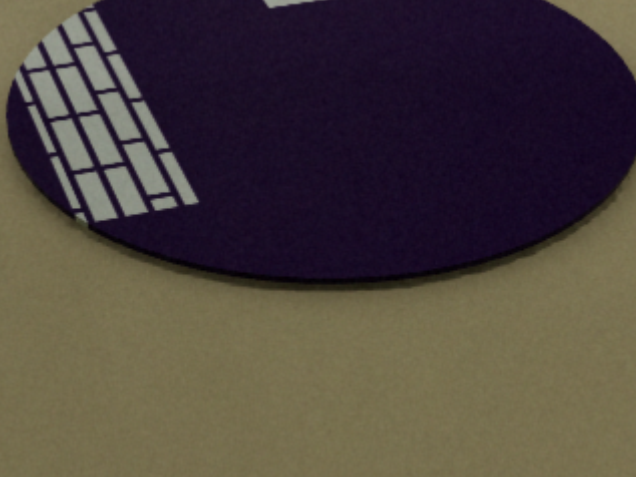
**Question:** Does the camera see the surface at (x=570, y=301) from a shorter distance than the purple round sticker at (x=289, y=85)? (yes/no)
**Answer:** yes

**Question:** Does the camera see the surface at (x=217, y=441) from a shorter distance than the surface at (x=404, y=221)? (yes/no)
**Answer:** yes

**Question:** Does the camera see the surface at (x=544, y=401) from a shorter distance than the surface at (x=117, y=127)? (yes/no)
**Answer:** yes

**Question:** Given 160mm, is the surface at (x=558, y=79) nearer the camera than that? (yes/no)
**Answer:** no

